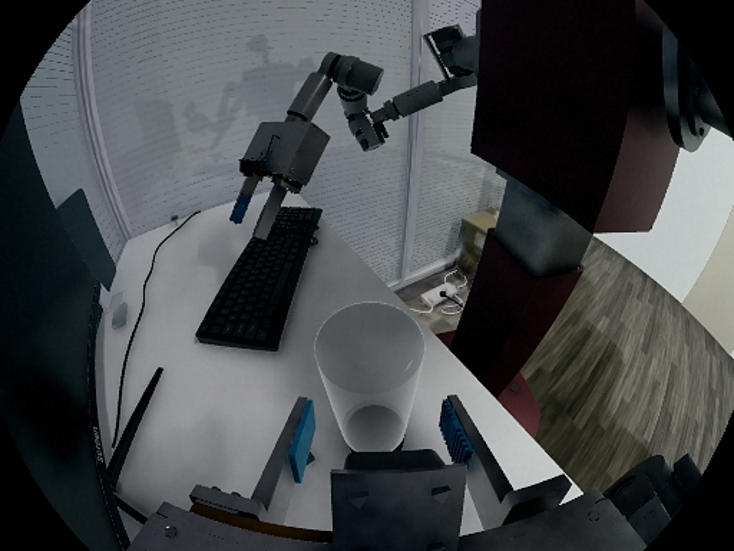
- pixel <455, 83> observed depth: 492 millimetres
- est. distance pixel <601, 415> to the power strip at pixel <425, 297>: 1182 millimetres
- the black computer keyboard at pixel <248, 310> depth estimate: 392 millimetres
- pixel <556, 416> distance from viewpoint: 886 millimetres
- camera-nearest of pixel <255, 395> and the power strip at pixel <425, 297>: Pixel <255, 395>
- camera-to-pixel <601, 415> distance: 831 millimetres
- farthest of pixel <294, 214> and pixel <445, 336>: Pixel <445, 336>
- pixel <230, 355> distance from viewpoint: 349 millimetres
